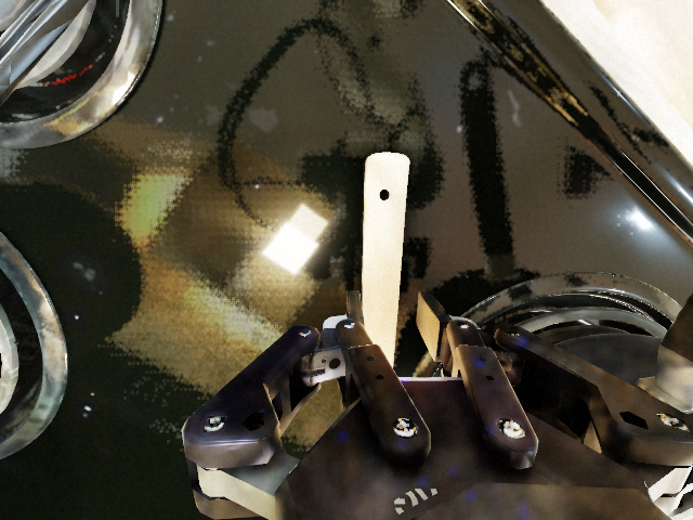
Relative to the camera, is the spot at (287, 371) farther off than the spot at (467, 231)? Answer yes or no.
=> no
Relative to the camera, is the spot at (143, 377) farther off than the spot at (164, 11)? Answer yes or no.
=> yes
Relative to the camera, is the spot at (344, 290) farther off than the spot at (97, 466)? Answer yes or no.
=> no
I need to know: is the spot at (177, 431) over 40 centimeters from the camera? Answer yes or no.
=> no
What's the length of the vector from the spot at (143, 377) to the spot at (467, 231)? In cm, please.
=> 24 centimeters
